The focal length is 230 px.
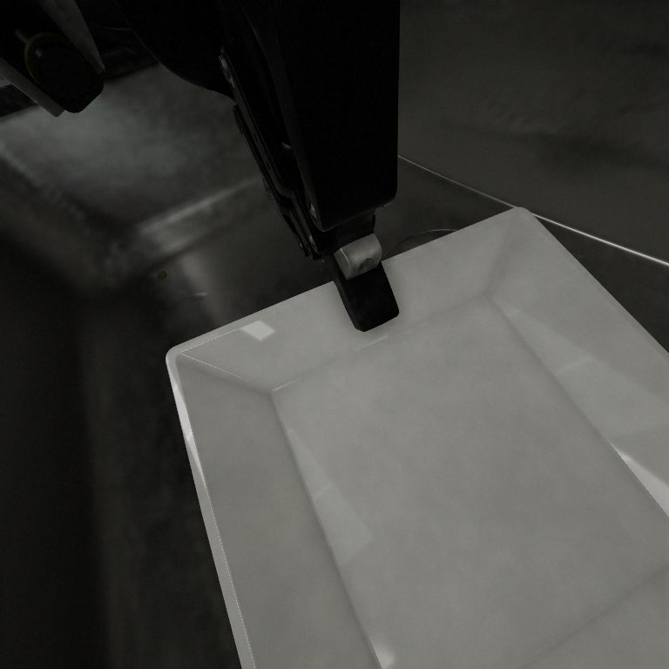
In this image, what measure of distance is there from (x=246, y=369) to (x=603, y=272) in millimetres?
276

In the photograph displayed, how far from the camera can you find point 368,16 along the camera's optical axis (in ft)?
0.149

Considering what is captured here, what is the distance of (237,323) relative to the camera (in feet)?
0.331

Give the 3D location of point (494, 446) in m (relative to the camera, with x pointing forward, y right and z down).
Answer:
(0.099, 0.068, 0.048)

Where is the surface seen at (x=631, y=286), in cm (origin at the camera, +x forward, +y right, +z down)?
(17.6, 22.6, -3.7)

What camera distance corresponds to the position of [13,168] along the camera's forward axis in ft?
0.629

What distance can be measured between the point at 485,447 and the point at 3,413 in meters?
0.230

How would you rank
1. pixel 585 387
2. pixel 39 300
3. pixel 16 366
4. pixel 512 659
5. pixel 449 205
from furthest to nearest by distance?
1. pixel 449 205
2. pixel 39 300
3. pixel 16 366
4. pixel 585 387
5. pixel 512 659

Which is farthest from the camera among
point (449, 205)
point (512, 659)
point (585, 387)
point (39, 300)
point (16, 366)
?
point (449, 205)

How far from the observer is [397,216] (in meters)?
0.261

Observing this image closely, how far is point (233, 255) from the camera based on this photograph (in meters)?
0.266

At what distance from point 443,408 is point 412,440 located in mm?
20

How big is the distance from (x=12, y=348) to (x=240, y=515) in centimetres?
17.8

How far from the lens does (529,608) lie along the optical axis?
0.270 ft

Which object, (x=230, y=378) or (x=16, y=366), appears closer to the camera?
(x=230, y=378)

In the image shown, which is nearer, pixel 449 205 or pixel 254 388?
pixel 254 388

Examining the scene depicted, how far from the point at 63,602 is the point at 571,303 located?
0.254 metres

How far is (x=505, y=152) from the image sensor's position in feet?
0.698

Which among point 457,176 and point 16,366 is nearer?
point 16,366

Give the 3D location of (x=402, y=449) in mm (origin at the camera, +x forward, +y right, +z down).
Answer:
(99, 29, 50)

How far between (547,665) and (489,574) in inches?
1.06

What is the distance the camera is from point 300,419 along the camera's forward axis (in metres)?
0.104

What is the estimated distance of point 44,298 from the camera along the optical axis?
18.6 cm
